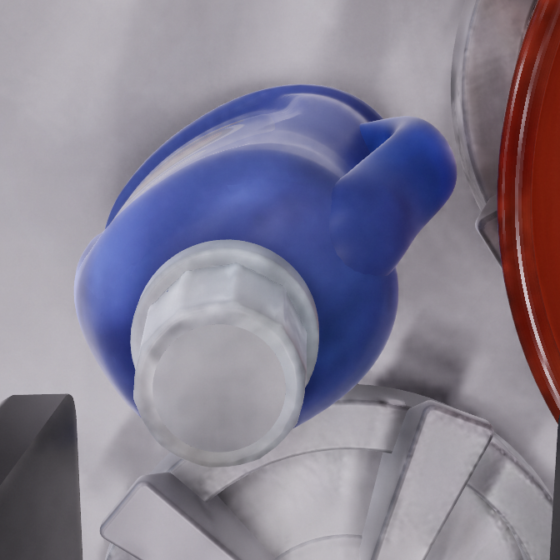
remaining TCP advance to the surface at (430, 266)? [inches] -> 6 in
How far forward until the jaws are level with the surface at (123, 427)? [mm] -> 141 mm
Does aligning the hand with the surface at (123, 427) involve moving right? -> No
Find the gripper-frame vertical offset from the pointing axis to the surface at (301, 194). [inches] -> Up by 1 in
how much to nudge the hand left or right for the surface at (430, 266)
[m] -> Right by 0.03 m
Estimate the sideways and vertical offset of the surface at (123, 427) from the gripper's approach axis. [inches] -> Left by 2 in, down by 2 in
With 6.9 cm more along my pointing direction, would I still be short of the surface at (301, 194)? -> No
